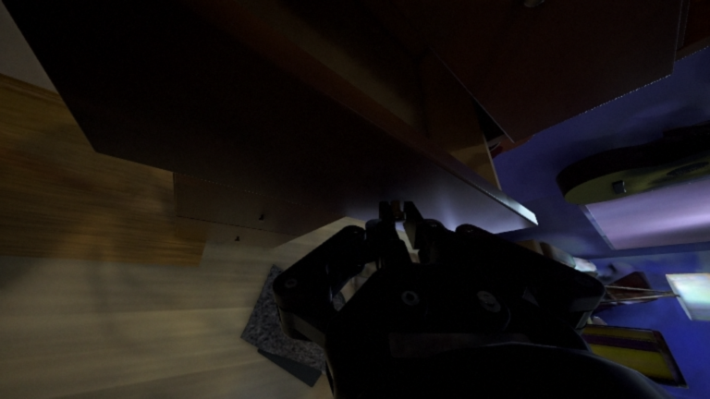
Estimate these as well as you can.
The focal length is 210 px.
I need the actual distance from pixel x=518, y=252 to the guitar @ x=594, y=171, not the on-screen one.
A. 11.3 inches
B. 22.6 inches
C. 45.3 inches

C. 45.3 inches

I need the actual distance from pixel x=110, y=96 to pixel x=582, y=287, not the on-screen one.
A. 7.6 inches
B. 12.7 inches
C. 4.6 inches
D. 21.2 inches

A. 7.6 inches

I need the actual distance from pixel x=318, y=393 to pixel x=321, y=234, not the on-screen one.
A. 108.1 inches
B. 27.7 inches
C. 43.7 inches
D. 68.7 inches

B. 27.7 inches

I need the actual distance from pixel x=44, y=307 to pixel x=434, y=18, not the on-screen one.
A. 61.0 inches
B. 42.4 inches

B. 42.4 inches

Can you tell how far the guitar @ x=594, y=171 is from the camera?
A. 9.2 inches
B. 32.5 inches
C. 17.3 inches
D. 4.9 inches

B. 32.5 inches

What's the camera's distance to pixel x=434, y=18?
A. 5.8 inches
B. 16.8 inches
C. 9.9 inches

A. 5.8 inches

